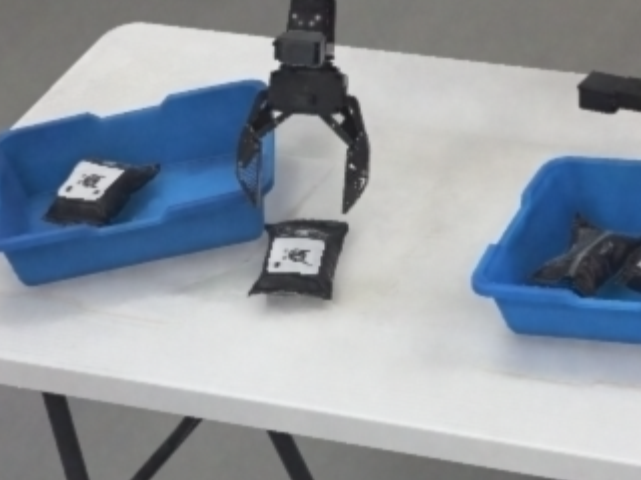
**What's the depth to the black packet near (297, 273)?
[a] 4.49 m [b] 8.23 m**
a

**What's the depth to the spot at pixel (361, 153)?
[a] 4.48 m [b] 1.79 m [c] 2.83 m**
a

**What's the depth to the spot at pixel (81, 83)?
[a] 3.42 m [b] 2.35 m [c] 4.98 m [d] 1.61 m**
c

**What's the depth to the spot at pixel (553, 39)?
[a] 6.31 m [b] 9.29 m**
a

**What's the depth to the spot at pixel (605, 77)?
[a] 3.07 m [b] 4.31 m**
b

